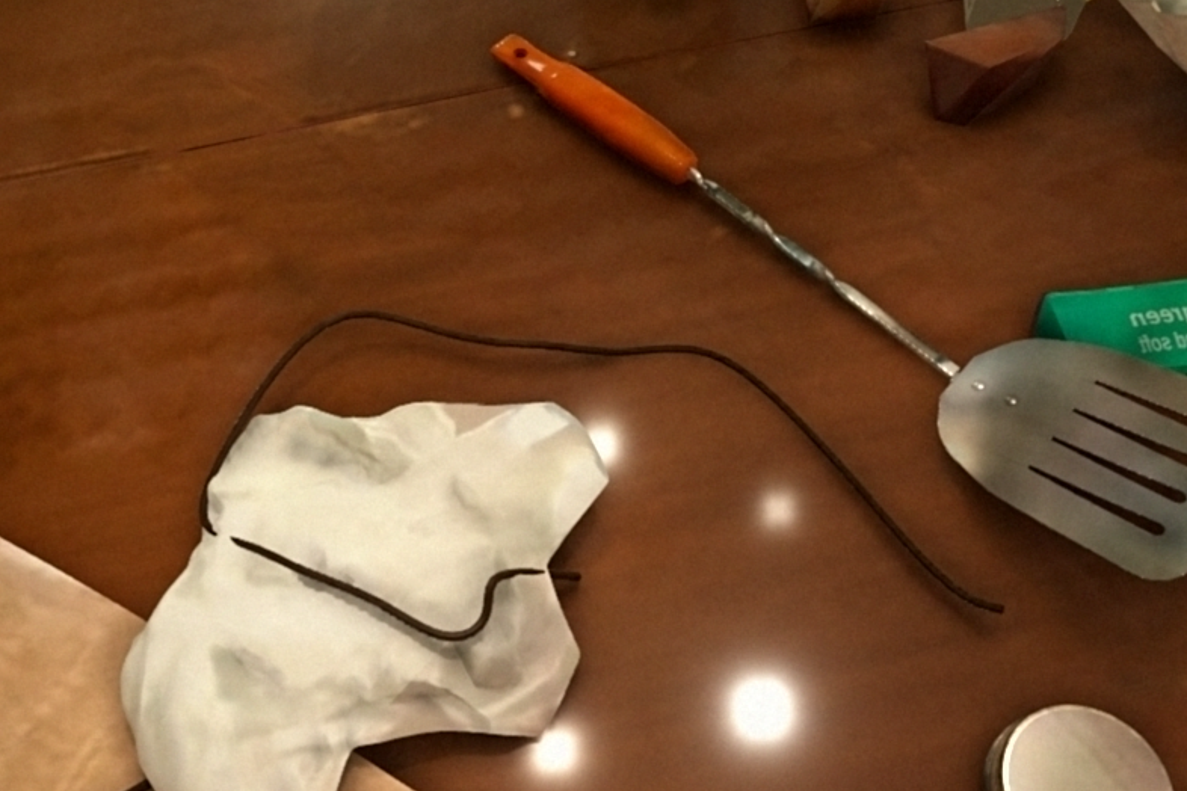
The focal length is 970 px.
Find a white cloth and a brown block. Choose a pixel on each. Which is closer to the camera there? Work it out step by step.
White cloth: pixel (236, 778), depth: about 23.1 cm
Brown block: pixel (962, 59), depth: about 36.1 cm
Compare the depths: 23.1 < 36.1
Closer to the camera: white cloth
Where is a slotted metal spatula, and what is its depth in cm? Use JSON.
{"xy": [985, 403], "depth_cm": 30.4}
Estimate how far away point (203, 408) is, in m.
0.31
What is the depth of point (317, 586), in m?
0.26
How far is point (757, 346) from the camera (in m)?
0.32
